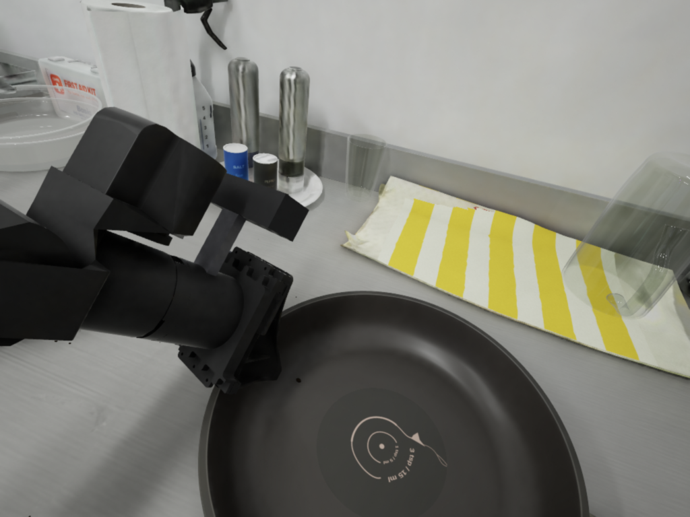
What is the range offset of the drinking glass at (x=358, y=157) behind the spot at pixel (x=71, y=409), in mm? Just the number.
315
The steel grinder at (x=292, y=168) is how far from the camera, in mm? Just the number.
676
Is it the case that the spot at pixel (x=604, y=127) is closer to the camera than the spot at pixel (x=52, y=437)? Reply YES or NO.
NO
